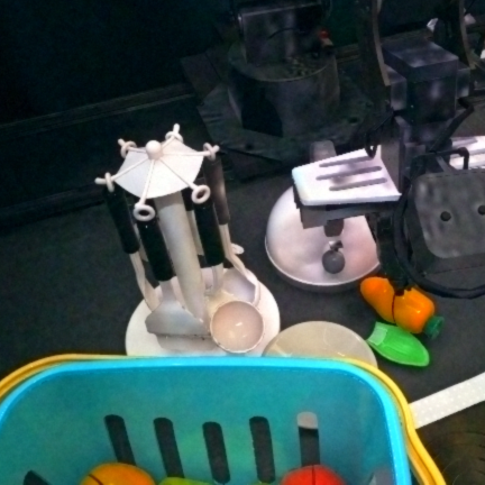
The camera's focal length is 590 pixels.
Operator: Distance from the husk leaf near (412, 353) to the toy ladle near (239, 335)? Use a full sentence.
Robot: The real-world distance between the toy ladle near (239, 335) and the husk leaf near (412, 353) is approximately 15.0 centimetres.
Operator: I'd like the real length of the husk leaf near (412, 353), please. Use a full sentence.
Robot: Along its longest axis, the husk leaf near (412, 353) measures 5.6 centimetres.
Operator: Find the distance between the toy ladle near (239, 335) and the camera. Use a full sentence.
Robot: From the lens, the toy ladle near (239, 335) is about 48.8 centimetres away.
